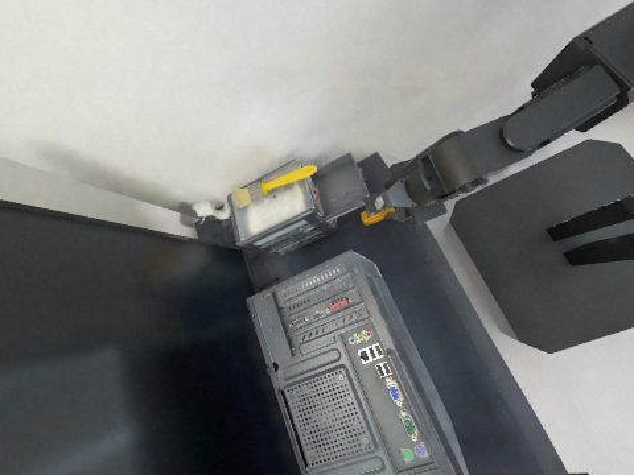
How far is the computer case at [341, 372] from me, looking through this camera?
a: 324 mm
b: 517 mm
a
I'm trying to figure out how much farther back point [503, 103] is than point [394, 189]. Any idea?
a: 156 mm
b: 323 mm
b
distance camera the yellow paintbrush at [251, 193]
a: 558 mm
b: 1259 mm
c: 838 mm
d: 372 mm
a
